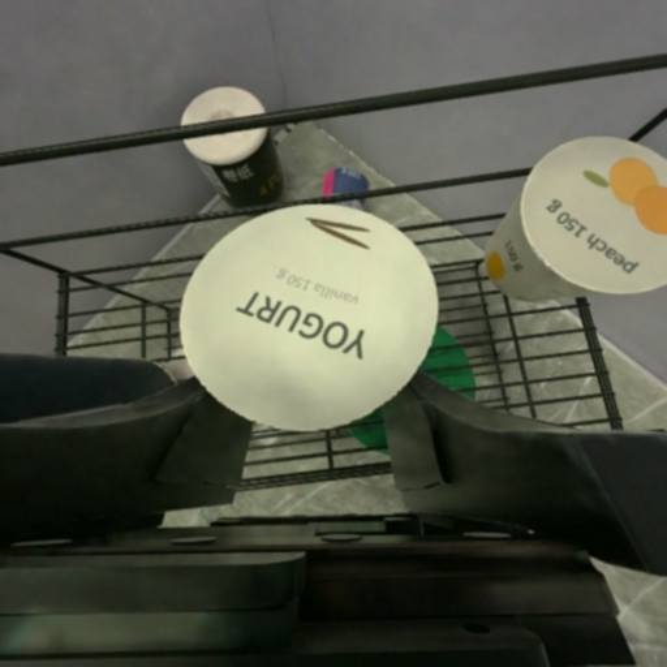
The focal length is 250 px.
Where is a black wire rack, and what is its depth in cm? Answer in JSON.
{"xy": [400, 100], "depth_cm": 10.7}
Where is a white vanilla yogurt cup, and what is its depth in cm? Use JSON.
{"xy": [331, 327], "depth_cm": 8.9}
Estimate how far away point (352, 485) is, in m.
0.313
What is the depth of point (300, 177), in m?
0.379
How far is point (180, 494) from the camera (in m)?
0.072
